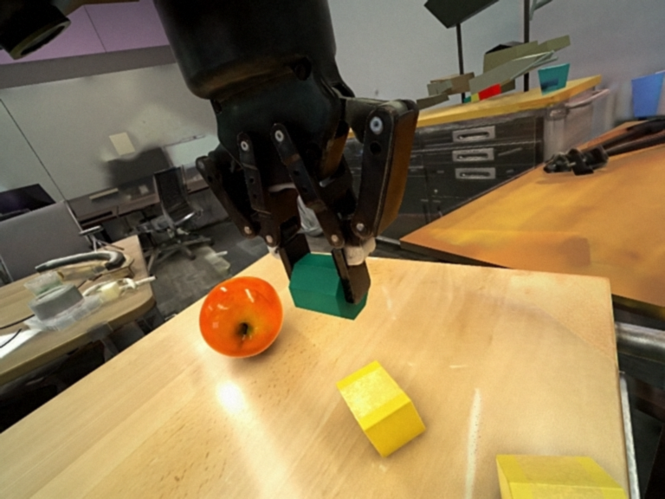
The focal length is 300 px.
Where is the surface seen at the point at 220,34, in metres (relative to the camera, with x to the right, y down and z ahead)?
(-0.041, -0.079, 0.111)

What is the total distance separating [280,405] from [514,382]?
6.75 inches

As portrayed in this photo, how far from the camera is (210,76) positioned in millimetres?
120

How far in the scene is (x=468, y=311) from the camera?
27.7 cm

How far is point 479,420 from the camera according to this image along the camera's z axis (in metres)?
0.19

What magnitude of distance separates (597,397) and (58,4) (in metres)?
0.32

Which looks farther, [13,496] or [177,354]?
[177,354]

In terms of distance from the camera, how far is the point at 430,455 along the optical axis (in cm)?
17.8

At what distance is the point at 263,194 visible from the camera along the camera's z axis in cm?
16.6

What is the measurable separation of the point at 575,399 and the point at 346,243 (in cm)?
17.2

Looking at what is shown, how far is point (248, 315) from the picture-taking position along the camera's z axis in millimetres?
265

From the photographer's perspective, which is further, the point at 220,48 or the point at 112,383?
the point at 112,383

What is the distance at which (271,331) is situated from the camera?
278 mm

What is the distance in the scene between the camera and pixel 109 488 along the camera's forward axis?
0.693ft

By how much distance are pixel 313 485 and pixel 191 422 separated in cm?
12.2

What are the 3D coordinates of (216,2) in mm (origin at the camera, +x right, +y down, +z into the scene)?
(-41, -87, 106)

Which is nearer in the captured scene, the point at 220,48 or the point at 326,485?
the point at 220,48
